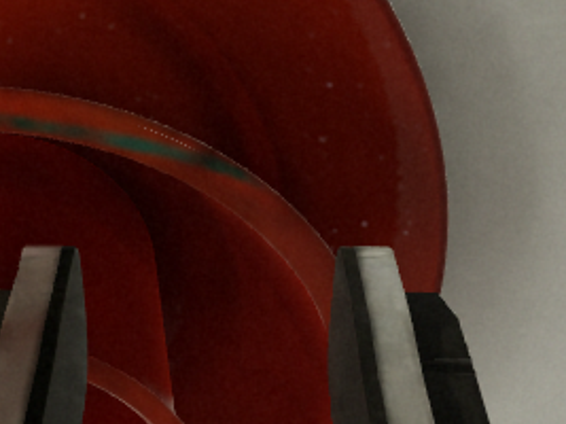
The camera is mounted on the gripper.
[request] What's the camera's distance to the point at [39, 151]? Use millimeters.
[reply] 231mm
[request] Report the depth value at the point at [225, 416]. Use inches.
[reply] 10.5in
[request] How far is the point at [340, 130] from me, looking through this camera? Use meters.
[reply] 0.234m
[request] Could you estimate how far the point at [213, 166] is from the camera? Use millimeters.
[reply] 184mm
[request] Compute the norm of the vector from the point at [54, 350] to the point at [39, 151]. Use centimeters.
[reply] 12.9cm
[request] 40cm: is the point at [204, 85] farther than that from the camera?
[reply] no
